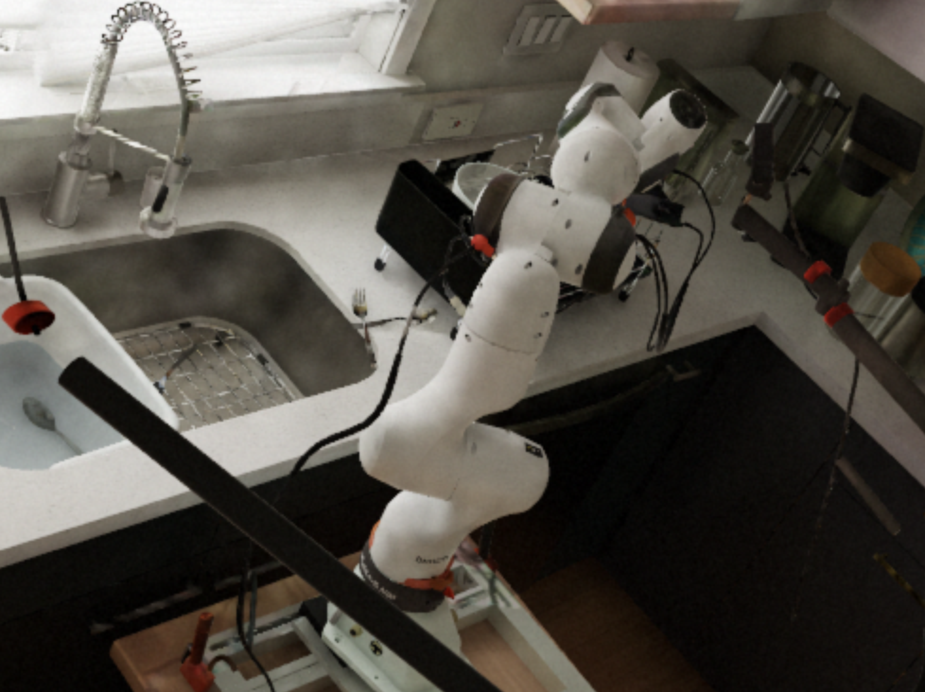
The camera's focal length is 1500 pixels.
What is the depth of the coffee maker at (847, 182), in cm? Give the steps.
True size ≈ 16.6 cm
Endpoints: (817, 163), (881, 204)
Size in pixels = √((881 - 817)² + (204 - 163)²) = 76 px
Distance = focal length × true size / size in pixels = 1500 × 16.6 / 76 = 327.6 cm
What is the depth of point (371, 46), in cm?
274.3
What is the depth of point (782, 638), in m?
3.268
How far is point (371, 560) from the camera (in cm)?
205.7
